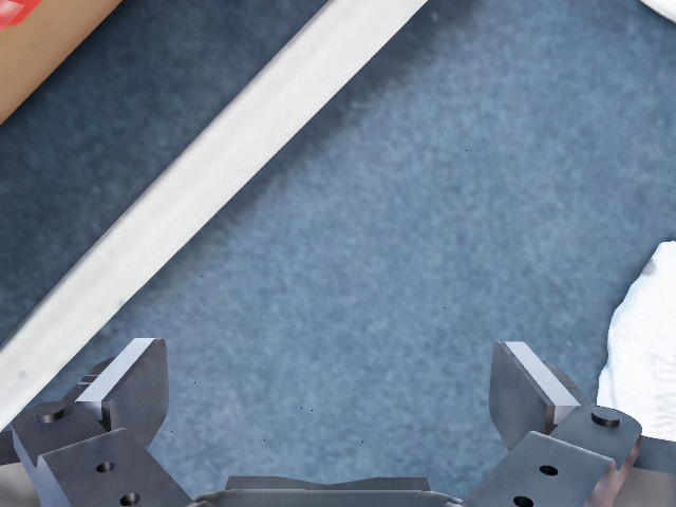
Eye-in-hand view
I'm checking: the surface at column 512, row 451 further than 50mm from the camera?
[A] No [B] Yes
[B]
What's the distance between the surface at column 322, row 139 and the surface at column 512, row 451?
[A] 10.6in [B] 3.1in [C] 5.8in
[A]
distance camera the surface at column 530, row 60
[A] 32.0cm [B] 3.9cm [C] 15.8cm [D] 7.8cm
[A]
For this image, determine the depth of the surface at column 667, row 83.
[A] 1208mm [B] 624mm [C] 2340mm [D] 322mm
[D]
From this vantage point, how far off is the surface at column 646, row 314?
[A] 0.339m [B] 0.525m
[A]
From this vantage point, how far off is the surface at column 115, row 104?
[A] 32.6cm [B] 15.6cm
[A]
